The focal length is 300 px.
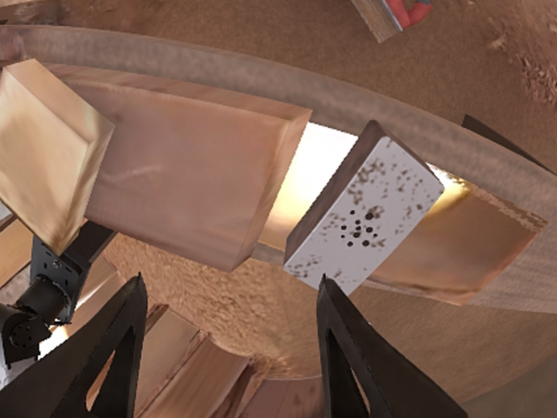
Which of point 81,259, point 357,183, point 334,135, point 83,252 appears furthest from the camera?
point 83,252

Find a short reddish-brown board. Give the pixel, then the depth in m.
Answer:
(165, 144), 0.193 m

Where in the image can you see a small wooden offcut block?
(69, 140)

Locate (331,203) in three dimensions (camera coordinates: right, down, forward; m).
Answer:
(0.035, -0.003, 0.196)

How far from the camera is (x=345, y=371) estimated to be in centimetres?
10.2

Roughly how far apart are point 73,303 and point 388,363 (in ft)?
1.574

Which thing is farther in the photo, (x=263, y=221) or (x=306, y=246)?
(x=263, y=221)

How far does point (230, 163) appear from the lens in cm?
19.7

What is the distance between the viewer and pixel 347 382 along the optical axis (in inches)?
3.93

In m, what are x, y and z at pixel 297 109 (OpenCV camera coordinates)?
(0.013, -0.065, 0.191)

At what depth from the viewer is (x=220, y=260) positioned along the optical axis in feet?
0.805

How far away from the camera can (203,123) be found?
0.183m

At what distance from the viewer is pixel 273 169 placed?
0.655 ft

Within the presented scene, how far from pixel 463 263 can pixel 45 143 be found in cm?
37.0

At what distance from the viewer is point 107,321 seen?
79mm

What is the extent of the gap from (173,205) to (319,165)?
0.114 metres

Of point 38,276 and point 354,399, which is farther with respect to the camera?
point 38,276

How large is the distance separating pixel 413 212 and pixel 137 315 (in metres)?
0.172

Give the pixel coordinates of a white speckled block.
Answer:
(339, 216)

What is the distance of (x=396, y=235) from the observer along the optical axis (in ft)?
0.659
